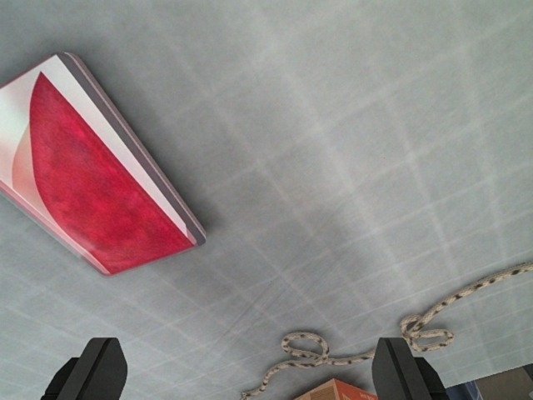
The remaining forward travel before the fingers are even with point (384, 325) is 0.134 m.
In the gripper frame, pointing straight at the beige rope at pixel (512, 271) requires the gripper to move down.
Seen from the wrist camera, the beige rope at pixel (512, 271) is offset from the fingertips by 0.211 m to the right.
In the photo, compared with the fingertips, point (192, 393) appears lower.
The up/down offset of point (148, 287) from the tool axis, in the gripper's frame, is 0.085 m down.
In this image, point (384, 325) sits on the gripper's right.
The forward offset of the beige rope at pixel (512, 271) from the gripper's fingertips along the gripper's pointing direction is 0.126 m.
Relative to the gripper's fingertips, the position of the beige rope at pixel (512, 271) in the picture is higher.
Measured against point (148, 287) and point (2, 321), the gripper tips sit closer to point (148, 287).
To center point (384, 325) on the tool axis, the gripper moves 0.122 m to the right and 0.162 m down.
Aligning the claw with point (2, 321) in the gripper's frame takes 0.212 m to the left and 0.117 m down.
